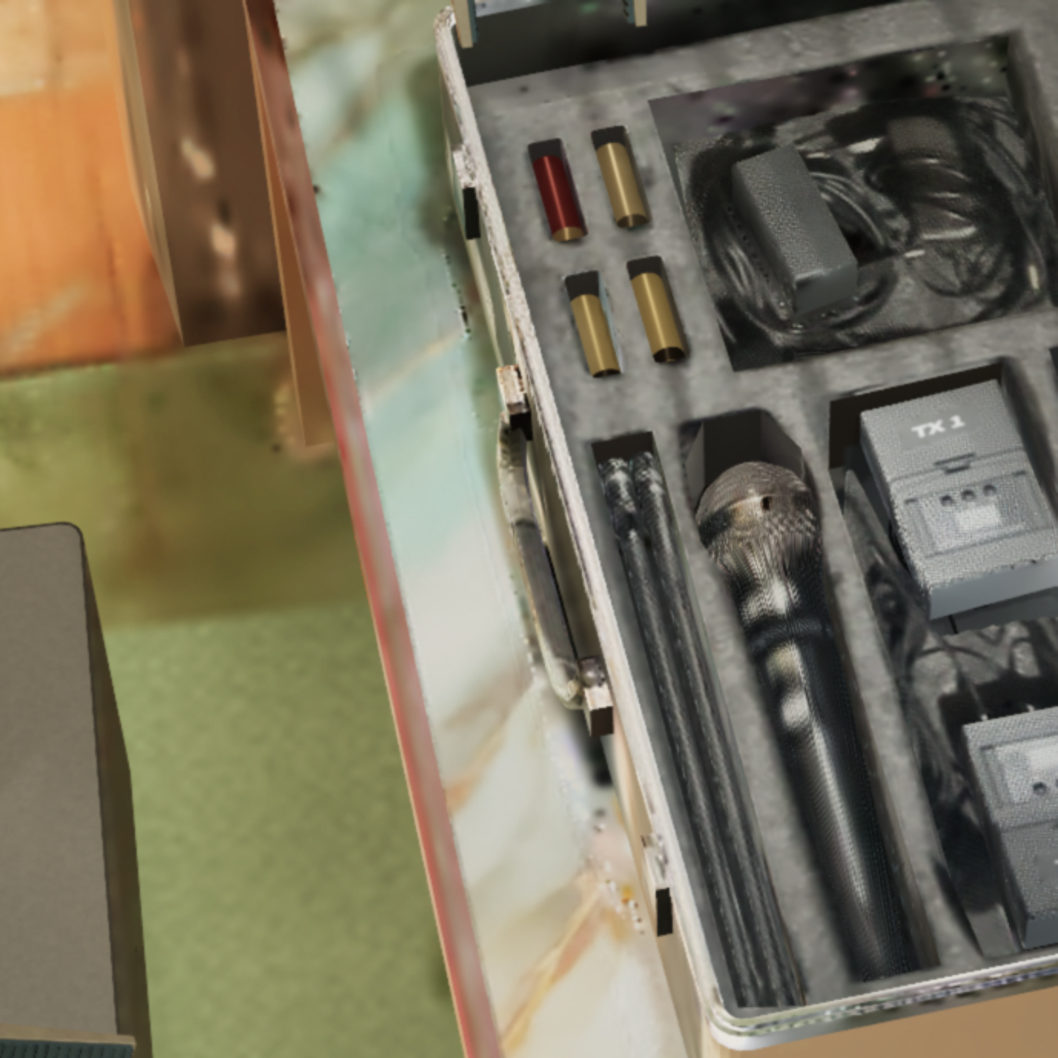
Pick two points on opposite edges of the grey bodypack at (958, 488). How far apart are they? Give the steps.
Actual size ≈ 9.1 cm
Endpoints: (923, 397), (1002, 600)
Size in the image = √((1002 − 923)² + (600 − 397)²) = 218 px
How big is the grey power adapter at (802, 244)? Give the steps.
Actual size ≈ 7.2 cm
Endpoints: (757, 156), (832, 302)
Size in the image = √((832 − 757)² + (302 − 156)²) = 164 px
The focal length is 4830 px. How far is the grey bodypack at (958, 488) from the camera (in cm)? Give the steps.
Depth = focal length × actual size / size in the image = 4830 × 9.1 / 218 = 201.6 cm
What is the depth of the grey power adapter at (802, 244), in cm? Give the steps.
Depth = focal length × actual size / size in the image = 4830 × 7.2 / 164 = 212.0 cm
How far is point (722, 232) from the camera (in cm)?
202.1
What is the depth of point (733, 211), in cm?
202.7
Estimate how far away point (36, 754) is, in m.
2.519
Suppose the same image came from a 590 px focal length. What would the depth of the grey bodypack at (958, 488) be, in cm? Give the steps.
Depth = focal length × actual size / size in the image = 590 × 9.1 / 218 = 24.6 cm
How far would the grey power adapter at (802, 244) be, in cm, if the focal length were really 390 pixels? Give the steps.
Depth = focal length × actual size / size in the image = 390 × 7.2 / 164 = 17.1 cm
